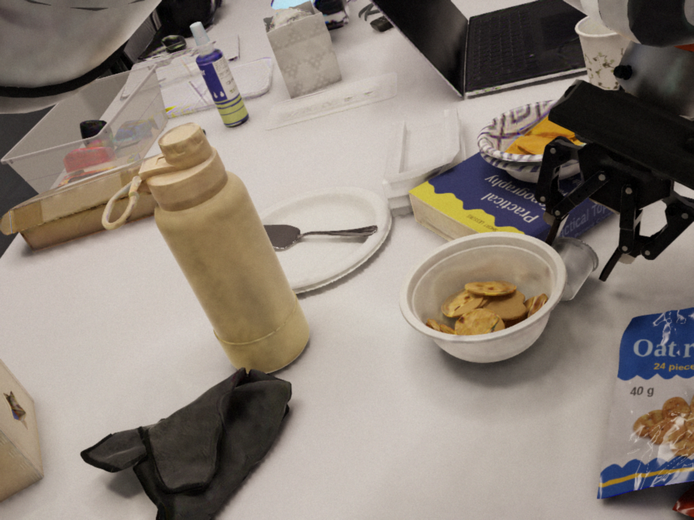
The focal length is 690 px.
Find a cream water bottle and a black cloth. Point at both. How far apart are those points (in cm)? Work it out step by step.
Cream water bottle: at (238, 268), depth ~ 64.5 cm
Black cloth: at (232, 428), depth ~ 62.0 cm
Difference across the image ~ 14.3 cm
Depth difference = 64.5 - 62.0 = 2.5 cm
Straight-line distance = sqrt(difference across the image**2 + depth difference**2) = sqrt(14.3**2 + 2.5**2) = 14.5 cm
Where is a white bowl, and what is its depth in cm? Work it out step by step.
Position in the image: (497, 255)
Edges: (422, 256), (545, 325)
Span in pixels = sqrt((545 - 422)**2 + (325 - 256)**2) = 141 px
Physical span ~ 14.2 cm
Distance = focal length * physical span / span in pixels = 690 * 14.2 / 141 = 69.5 cm
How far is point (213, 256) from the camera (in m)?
0.631
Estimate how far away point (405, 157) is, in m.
0.953
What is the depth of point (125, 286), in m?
0.953
